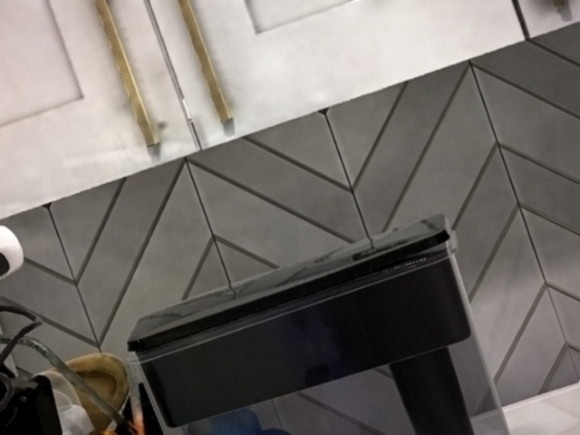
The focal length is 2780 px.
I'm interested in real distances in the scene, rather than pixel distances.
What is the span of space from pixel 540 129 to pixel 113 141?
1.634 feet

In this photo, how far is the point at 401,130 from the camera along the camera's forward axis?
9.055ft

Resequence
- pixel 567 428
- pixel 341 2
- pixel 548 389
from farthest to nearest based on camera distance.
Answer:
1. pixel 548 389
2. pixel 567 428
3. pixel 341 2

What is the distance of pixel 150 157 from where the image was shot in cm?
245.6

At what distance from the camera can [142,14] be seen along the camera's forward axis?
7.998 feet

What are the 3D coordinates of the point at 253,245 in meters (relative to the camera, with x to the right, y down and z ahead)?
(-0.037, 0.028, 2.790)

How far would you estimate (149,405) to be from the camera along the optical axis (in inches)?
101.31

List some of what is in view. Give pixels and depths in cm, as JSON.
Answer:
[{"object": "black lid", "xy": [255, 291], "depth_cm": 231.2}]

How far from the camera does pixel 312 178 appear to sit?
9.103 ft

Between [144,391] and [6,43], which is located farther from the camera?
[144,391]

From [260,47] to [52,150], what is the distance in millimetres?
207

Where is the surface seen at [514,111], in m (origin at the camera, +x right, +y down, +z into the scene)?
(0.221, -0.105, 2.748)

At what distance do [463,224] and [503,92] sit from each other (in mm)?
137

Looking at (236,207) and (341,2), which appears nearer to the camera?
(341,2)

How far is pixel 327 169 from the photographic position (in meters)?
2.772

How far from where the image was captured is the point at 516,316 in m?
2.779

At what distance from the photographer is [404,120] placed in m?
2.758
